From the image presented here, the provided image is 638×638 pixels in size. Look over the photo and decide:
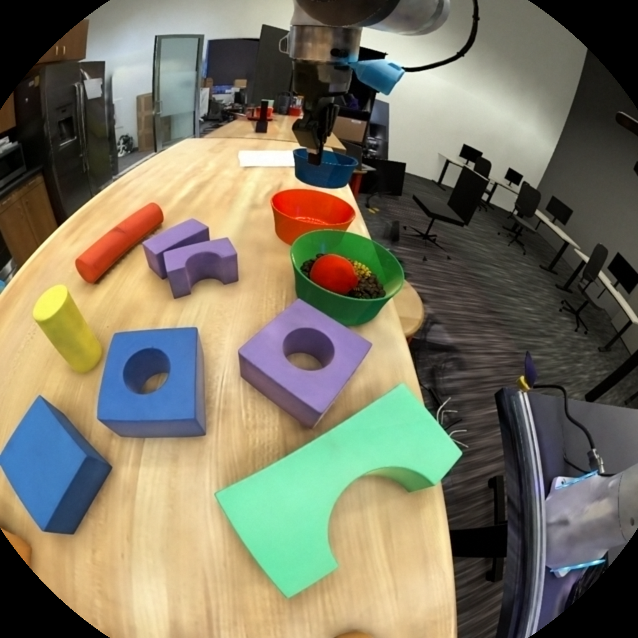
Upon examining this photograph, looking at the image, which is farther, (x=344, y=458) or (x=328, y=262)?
(x=328, y=262)

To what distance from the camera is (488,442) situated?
3.959ft

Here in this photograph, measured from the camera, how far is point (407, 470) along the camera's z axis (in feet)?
0.478

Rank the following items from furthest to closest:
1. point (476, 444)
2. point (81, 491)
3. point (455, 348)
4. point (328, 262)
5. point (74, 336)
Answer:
1. point (455, 348)
2. point (476, 444)
3. point (328, 262)
4. point (74, 336)
5. point (81, 491)

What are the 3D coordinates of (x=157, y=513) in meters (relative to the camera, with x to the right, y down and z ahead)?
(-0.111, 0.134, 0.121)

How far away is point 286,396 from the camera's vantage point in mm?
176

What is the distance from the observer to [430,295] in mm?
2028

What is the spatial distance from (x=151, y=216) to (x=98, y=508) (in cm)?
35.9

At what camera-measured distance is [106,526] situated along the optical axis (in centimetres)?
10.0

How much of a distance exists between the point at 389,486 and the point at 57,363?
32.4 centimetres

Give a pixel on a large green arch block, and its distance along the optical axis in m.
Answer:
(410, 450), 0.153 m

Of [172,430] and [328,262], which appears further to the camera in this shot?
[328,262]

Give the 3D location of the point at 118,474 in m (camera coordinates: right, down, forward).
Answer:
(-0.148, 0.115, 0.130)

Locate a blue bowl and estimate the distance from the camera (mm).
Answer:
(339, 167), 383 mm

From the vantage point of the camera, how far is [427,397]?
1.371 meters

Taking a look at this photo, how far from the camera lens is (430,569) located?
0.395ft

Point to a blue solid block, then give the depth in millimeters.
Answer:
(51, 448), 94 millimeters

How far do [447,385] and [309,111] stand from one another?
1.577 metres

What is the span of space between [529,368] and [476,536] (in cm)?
42.8

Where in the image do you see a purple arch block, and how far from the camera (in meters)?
(189, 270), 0.248 meters

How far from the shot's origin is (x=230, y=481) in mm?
152
